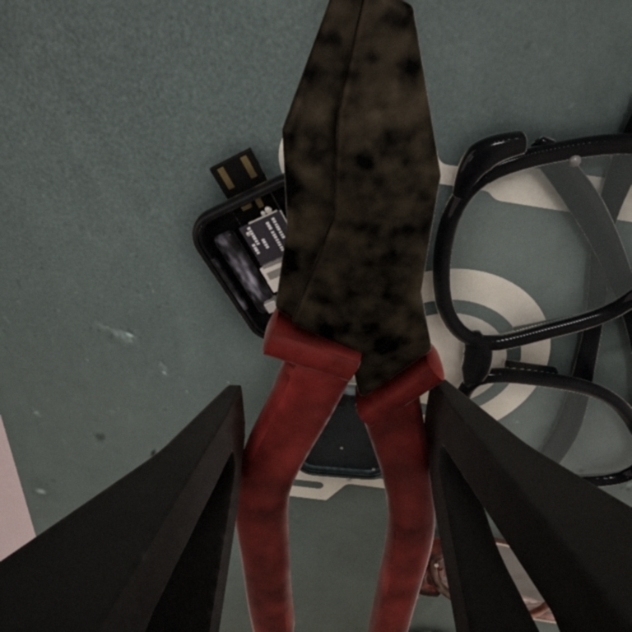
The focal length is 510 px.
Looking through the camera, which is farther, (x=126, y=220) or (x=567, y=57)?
(x=126, y=220)

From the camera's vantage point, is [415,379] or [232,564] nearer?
[415,379]

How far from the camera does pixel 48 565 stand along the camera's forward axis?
5.5 cm

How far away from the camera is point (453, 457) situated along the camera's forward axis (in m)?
0.093

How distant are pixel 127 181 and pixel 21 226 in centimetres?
3.8

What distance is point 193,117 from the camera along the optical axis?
0.135 metres

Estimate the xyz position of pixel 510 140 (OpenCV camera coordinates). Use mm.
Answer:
(47, -42, 123)

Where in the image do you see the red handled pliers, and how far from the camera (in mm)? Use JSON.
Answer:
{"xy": [368, 76], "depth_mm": 71}

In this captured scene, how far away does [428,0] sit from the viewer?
0.119 m

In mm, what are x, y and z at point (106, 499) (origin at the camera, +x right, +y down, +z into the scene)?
(-28, 24, 67)

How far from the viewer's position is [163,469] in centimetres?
7.5

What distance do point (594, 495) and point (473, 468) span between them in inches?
0.81

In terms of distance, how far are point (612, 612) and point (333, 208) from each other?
0.061 meters

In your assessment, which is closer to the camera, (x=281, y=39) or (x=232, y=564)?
(x=281, y=39)

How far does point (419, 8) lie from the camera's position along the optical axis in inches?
4.71

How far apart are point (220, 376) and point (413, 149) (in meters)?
0.127

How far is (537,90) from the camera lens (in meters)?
0.129

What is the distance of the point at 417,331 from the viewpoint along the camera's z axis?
0.306ft
